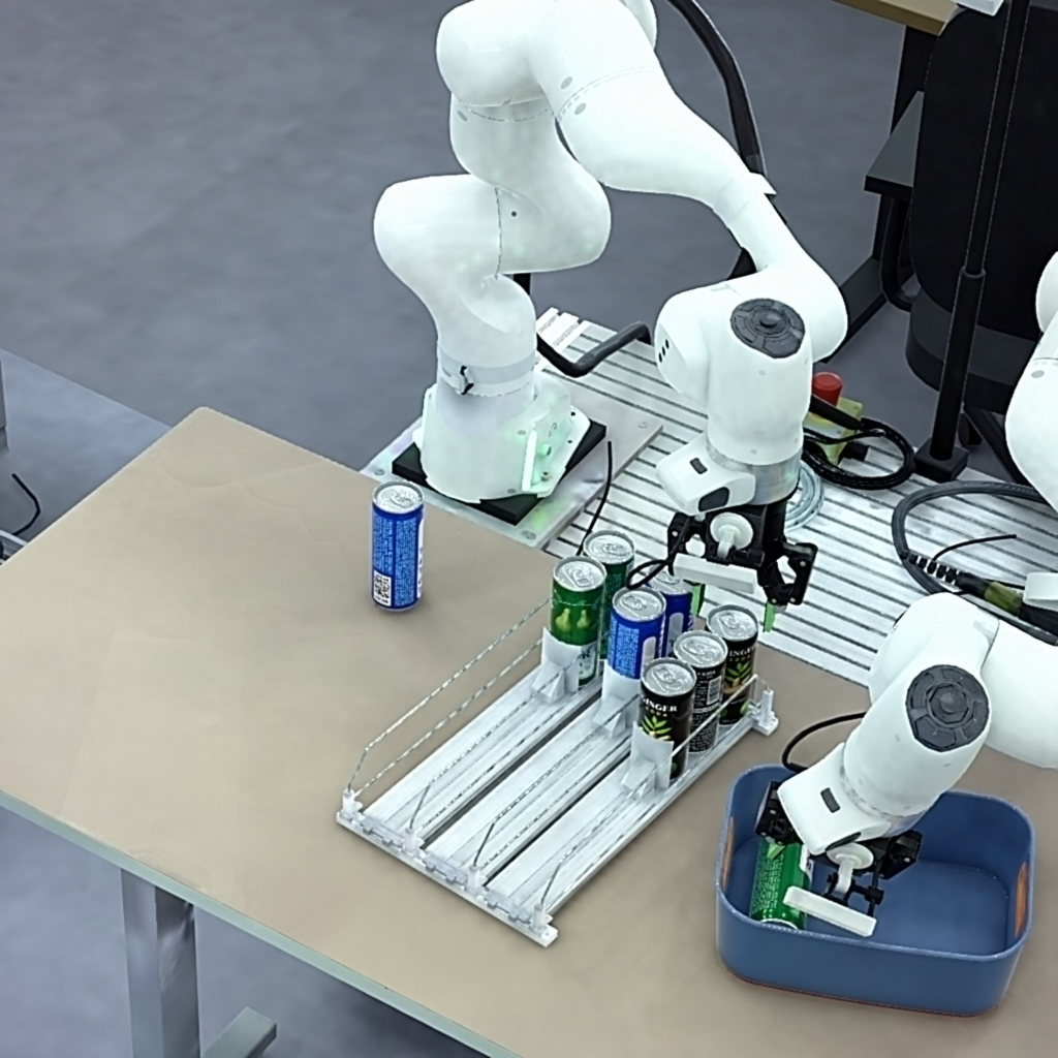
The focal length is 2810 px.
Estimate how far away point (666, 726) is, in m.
2.65
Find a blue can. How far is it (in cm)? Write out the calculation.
Pixel: (648, 609)
Opposite edges: (609, 629), (663, 635)
Span in the image = √((663 − 609)² + (635 − 629)²) = 54 px
Actual span ≈ 5.2 cm
Distance = focal length × actual span ÷ span in the image = 2810 × 5.2 ÷ 54 = 270.6 cm
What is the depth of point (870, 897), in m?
2.34
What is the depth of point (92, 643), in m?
2.83
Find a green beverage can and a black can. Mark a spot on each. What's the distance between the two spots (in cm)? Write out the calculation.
Green beverage can: pixel (587, 590), depth ≈ 271.5 cm
Black can: pixel (667, 707), depth ≈ 263.4 cm
Difference across the image ≈ 13.1 cm
Depth difference = 271.5 − 263.4 = 8.1 cm
Total distance = √(difference across the image² + depth difference²) = √(13.1² + 8.1²) = 15.4 cm
